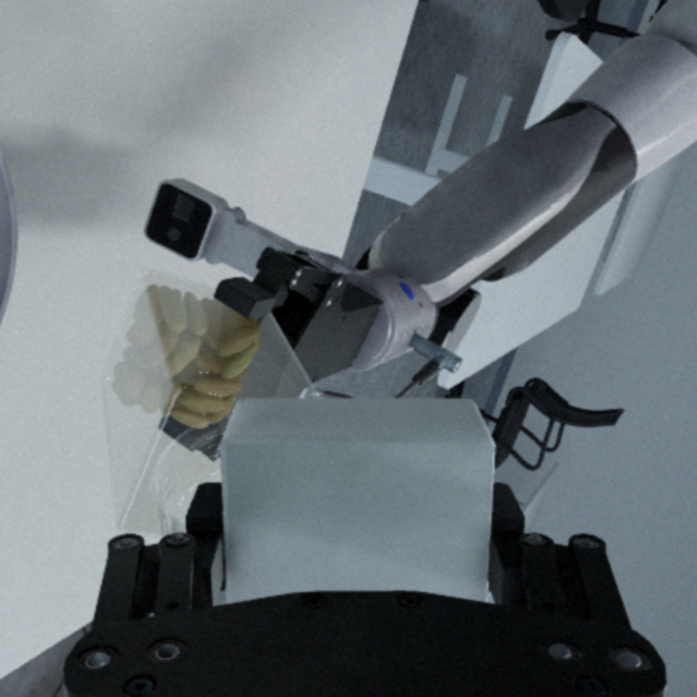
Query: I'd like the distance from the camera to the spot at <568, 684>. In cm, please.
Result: 11.6 centimetres
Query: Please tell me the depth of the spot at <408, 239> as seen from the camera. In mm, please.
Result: 522 millimetres
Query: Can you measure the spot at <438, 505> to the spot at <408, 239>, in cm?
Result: 36.7 centimetres
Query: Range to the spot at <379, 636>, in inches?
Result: 5.0 inches
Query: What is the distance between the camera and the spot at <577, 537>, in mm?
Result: 166 millimetres
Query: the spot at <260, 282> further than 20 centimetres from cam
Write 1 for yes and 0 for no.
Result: 1
